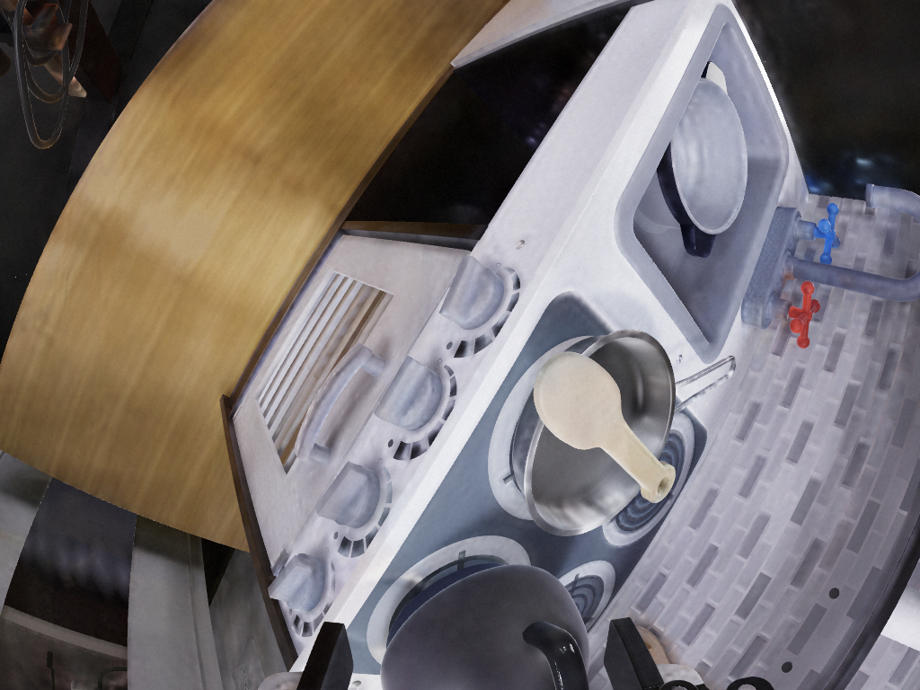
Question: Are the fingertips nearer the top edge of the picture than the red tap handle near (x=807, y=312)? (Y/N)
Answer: N

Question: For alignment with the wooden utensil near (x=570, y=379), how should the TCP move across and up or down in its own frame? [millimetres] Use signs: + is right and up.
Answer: [44, 83]

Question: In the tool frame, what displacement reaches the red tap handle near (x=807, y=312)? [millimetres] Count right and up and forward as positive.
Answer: [280, 120, 168]

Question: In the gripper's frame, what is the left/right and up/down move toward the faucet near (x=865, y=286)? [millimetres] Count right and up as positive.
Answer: [322, 143]

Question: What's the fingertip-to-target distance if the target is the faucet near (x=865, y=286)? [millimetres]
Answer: 376

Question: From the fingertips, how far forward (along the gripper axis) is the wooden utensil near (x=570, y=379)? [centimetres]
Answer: 6.1

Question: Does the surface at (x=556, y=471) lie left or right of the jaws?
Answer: right

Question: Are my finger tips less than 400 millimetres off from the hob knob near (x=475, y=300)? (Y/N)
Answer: Y

